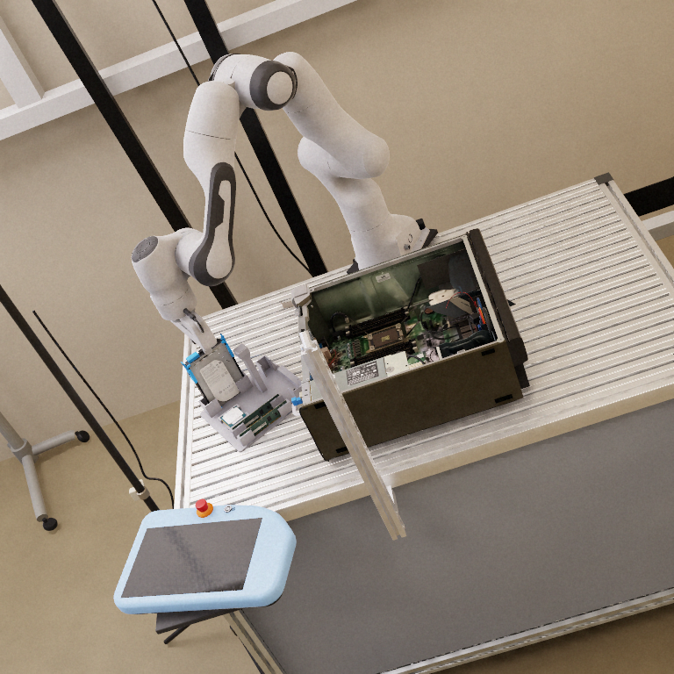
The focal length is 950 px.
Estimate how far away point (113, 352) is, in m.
3.625
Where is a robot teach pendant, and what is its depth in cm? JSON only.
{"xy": [201, 570], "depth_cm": 185.8}
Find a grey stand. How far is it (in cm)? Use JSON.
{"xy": [16, 444], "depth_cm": 369.8}
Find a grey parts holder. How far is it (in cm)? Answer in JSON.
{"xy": [263, 389], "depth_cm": 227.6}
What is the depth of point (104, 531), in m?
3.360
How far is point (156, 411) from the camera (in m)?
3.792
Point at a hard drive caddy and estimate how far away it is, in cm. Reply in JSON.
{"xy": [215, 373], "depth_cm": 224.4}
